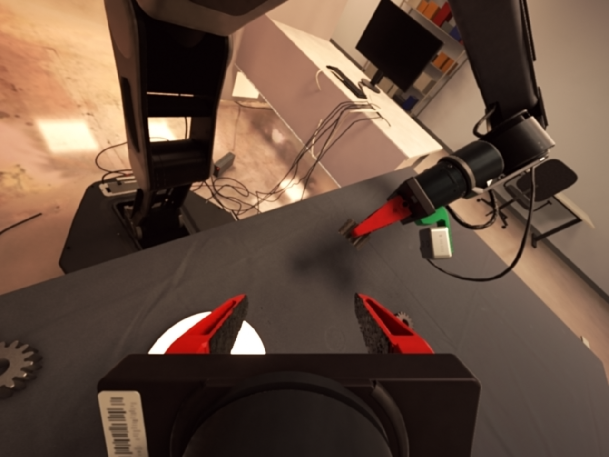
(1) In three-dimensional space, how far apart are the point at x=437, y=366 and the metal gear @ x=344, y=229?
Solution: ~257 mm
(2) Is the point at x=437, y=366 at less than 120 mm from the camera?
Solution: yes
(3) Compute the depth difference, the point at x=79, y=212 minus the metal gear @ x=344, y=229.
Solution: ~507 mm
(4) Distance from camera: which is greater, the point at x=563, y=330 or the point at x=345, y=370?
Solution: the point at x=563, y=330
(5) How far away from the viewer does the point at x=398, y=399 sit?
Solution: ~65 mm
